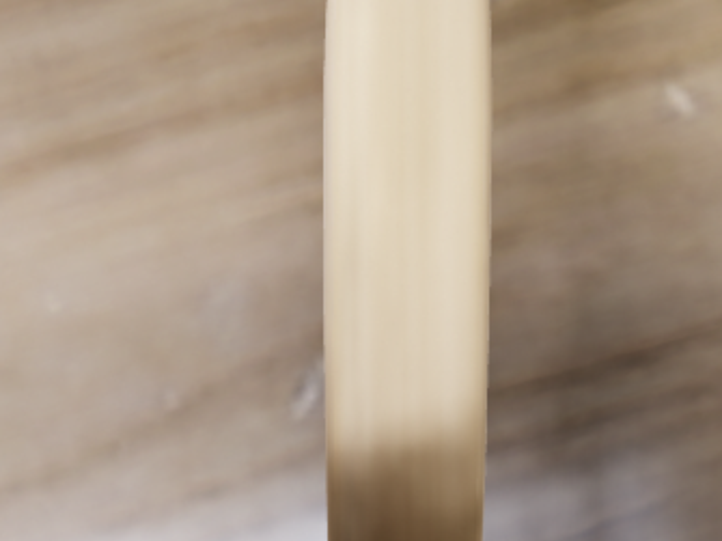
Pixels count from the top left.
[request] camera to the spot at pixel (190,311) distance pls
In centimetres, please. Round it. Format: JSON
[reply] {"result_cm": 17}
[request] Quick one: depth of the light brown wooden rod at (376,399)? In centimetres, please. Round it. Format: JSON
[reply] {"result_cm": 10}
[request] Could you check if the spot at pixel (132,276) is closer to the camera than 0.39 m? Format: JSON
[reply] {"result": true}
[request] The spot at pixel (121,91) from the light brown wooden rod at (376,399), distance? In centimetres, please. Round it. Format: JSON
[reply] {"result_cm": 9}
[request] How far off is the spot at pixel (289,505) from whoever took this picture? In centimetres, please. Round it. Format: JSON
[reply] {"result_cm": 17}
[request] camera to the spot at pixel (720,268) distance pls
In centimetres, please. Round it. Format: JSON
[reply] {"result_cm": 17}
